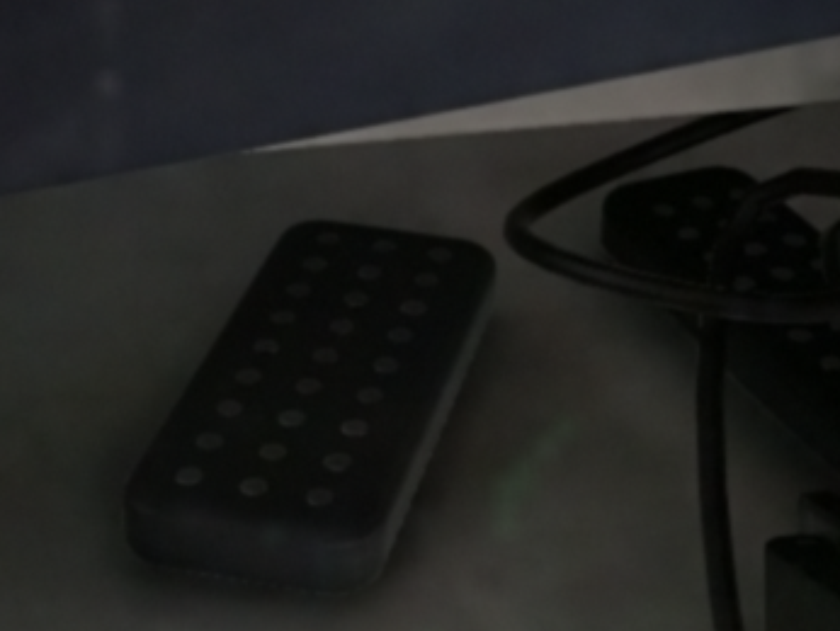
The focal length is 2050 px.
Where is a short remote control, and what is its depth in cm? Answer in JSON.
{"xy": [297, 506], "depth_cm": 46.2}
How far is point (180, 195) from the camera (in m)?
0.620
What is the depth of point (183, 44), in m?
0.200
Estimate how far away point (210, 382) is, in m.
0.502
